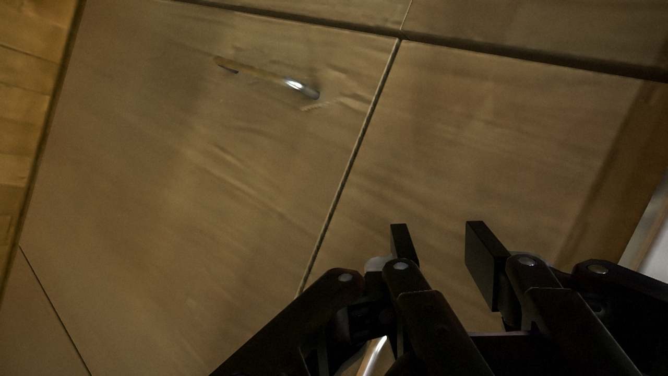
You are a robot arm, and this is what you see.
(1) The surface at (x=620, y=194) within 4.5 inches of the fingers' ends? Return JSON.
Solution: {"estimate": true}
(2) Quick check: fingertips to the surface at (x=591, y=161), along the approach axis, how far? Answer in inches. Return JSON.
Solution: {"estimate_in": 1.0}
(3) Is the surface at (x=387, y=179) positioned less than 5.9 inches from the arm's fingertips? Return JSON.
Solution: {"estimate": true}
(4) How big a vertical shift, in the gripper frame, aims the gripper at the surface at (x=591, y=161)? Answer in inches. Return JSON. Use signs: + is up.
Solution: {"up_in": 1.3}
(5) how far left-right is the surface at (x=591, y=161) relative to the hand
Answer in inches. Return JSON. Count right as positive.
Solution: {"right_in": 3.0}
